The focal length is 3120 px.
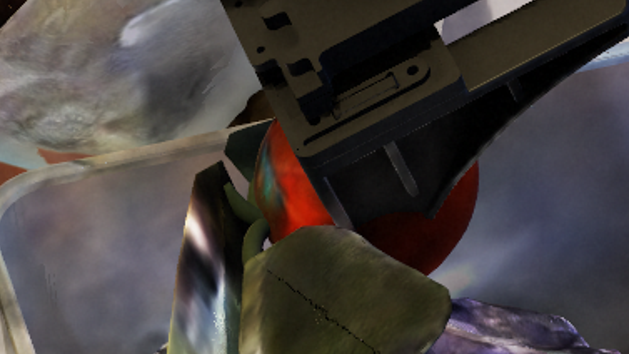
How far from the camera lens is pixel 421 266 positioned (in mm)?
917

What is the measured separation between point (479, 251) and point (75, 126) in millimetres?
161

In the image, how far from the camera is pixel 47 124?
1.180m

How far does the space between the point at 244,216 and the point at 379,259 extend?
79mm

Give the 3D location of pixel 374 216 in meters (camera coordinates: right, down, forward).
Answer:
(0.017, 0.011, 0.899)

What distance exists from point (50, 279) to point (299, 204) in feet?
0.674

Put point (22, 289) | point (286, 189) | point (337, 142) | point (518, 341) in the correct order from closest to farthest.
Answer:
point (337, 142) → point (286, 189) → point (22, 289) → point (518, 341)

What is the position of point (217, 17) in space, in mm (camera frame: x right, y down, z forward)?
(-35, -58, 1145)

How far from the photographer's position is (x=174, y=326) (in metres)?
0.849

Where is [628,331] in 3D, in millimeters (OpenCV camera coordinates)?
(120, 59, 1199)

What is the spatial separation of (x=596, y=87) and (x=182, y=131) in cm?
17.2

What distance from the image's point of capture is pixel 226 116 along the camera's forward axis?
120.6cm

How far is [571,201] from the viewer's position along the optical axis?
1.145m

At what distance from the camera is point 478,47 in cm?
85.7

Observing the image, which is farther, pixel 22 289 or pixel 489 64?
pixel 22 289

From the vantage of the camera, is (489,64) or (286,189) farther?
(286,189)

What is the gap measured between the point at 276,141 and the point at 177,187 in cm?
16.7

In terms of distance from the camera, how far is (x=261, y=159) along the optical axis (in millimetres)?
924

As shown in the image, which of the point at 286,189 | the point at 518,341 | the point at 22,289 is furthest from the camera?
the point at 518,341

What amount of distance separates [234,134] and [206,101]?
209 mm

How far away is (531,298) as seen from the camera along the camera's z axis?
3.843ft

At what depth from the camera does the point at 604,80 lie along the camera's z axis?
1.112m

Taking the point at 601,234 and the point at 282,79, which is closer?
the point at 282,79
